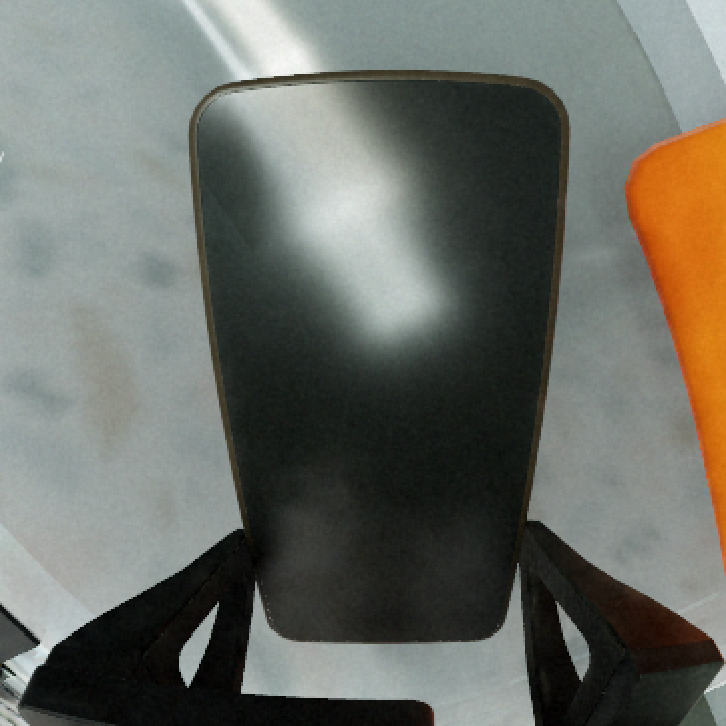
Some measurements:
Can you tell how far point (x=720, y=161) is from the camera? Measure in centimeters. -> 9.5 centimeters
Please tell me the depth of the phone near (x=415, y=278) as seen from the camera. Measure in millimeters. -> 104 millimeters
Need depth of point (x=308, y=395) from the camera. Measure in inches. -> 4.5 inches
